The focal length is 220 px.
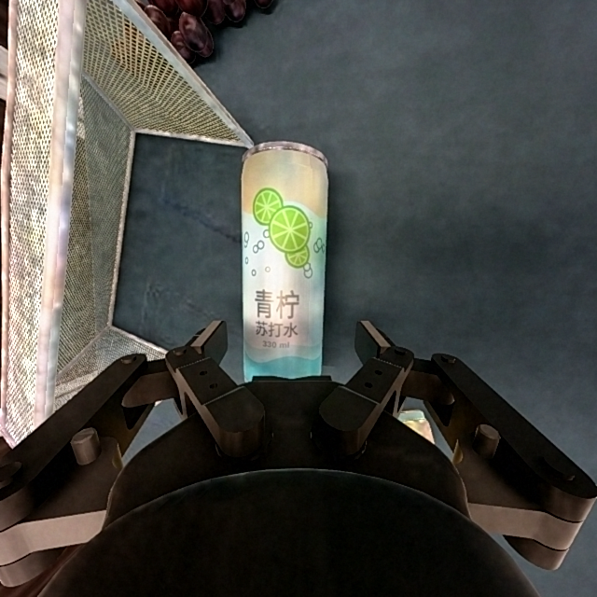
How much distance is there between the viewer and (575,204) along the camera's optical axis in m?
0.138

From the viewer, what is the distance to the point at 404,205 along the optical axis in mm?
157

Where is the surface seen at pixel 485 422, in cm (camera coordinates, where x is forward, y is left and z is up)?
(6.7, -5.6, -3.7)

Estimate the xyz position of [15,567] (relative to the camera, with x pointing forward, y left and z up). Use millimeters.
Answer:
(48, 61, -58)

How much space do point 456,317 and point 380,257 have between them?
0.227 feet

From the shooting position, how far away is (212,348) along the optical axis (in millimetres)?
119

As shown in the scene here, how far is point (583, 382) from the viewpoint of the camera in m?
0.149

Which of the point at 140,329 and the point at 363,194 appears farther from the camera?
the point at 140,329

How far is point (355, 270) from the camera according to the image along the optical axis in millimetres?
170

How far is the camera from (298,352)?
134mm

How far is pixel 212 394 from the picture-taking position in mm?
67

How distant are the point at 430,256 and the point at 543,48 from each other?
0.131 meters

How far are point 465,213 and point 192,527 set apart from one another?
19.5cm

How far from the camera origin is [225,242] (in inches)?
7.44

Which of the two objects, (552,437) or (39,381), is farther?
(552,437)

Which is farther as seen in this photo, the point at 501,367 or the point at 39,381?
the point at 501,367

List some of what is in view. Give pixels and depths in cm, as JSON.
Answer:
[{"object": "mesh container", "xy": [62, 166], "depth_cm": 7.6}]

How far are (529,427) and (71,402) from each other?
0.138m
